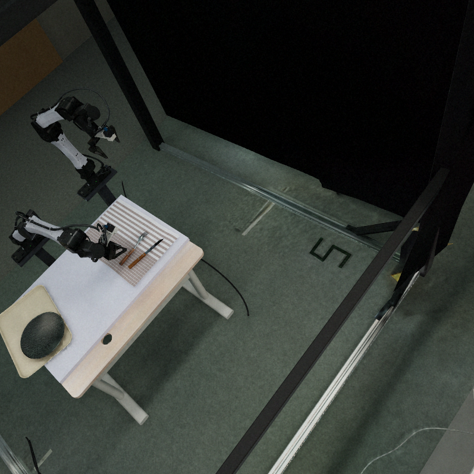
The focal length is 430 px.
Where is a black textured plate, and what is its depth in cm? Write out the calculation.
Pixel: (50, 325)
Endpoints: (23, 353), (60, 317)
Size in pixels = √((60 − 23)² + (353 − 317)²) = 52 px
Real size ≈ 20.8 cm
Depth = focal length × real size ÷ size in pixels = 430 × 20.8 ÷ 52 = 172.0 cm
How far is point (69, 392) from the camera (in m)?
1.698
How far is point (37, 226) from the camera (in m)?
1.720
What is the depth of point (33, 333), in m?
1.858
